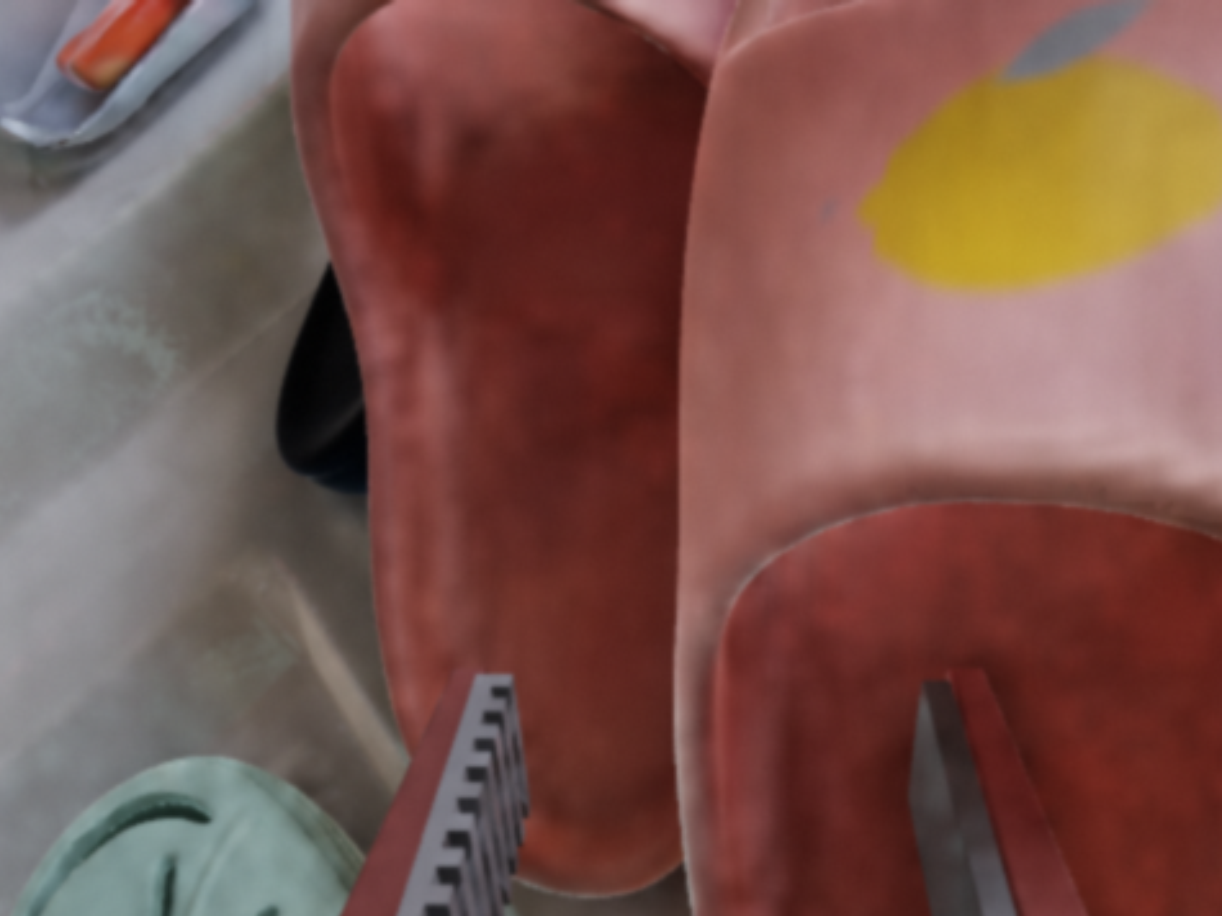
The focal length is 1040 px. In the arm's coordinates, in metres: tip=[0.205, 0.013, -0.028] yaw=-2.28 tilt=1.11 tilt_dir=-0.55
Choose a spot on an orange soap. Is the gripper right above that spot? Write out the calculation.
Orange soap: at (93, 60)
Where the gripper would land: (810, 836)
Gap right in the image ≈ -0.222 m
Gap up in the image ≈ 0.259 m
Image right, in the arm's axes = (cos(yaw), sin(yaw)) = (cos(-2.28), sin(-2.28)) = (-0.651, -0.759)
Image up, in the arm's axes = (-sin(yaw), cos(yaw)) = (0.759, -0.651)
Move = gap right * image right + gap up * image up = -0.222 * (-0.651, -0.759) + 0.259 * (0.759, -0.651) = (0.341, 0.000) m
Goal = tip + move = (0.205, 0.013) + (0.341, 0.000) = (0.546, 0.013) m
Length of the move = sqrt(0.341^2 + 0.000^2) = 0.341 m
Lined up (within 0.02 m)? 0.341 >= 0.02, so no
